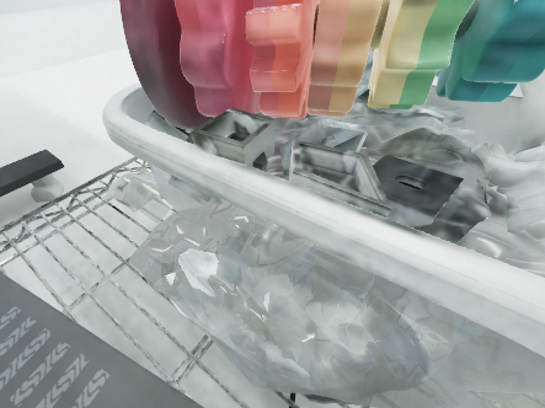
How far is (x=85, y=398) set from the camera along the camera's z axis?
74 mm

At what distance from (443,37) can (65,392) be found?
23.1cm

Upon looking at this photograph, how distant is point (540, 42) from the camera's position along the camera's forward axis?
0.15 m

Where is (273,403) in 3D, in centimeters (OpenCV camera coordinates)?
(-0.4, 21.1, 28.0)

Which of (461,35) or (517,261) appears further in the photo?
(461,35)

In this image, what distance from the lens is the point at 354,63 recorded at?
156 mm

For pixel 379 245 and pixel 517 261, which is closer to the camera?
pixel 379 245

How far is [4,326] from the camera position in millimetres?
85

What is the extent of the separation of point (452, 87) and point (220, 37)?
153mm

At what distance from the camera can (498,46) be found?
0.514 ft

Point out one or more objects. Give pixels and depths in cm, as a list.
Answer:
- grey hollow block [246,129]: 15.9 cm
- stacking gear [347,37]: 15.2 cm

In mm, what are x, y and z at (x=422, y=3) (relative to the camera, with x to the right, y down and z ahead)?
(72, -100, 142)

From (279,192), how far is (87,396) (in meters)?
0.10

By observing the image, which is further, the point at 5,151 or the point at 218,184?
the point at 5,151

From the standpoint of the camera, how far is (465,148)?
0.681ft

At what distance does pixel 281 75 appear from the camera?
164 millimetres

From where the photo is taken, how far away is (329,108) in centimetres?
18.9

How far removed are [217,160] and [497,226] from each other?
0.14 m
